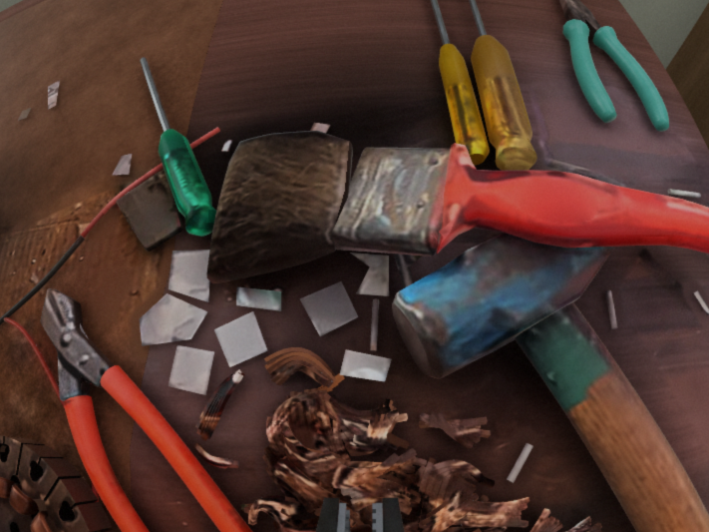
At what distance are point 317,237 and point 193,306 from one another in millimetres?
70

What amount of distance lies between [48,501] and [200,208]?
154mm

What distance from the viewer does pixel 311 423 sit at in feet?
0.534

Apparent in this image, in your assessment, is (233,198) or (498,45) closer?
(233,198)

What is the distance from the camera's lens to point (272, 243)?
17.4 cm

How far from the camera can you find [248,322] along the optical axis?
18.4 centimetres

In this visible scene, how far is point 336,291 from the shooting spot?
0.617ft

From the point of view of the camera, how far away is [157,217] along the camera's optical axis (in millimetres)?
205

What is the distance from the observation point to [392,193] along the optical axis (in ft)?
0.544

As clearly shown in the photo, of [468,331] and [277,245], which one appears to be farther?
[277,245]

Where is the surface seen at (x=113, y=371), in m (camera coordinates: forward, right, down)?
(0.167, -0.109, 0.045)

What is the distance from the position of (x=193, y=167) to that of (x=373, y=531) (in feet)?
0.596

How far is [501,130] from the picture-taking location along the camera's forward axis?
0.201m

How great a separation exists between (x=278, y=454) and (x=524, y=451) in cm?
10.2

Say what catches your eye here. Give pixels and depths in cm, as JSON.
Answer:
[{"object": "hammer", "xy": [635, 458], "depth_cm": 12.7}, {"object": "yellow handled screwdriver", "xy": [470, 131], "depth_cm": 20.4}, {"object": "red handled wire cutters", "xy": [93, 363], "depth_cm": 17.0}, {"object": "red handled paint brush", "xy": [395, 199], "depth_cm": 16.4}]

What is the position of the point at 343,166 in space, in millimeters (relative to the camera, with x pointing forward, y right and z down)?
(171, -5, -41)

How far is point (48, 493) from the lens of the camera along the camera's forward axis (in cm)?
13.6

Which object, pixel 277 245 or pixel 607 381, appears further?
pixel 277 245
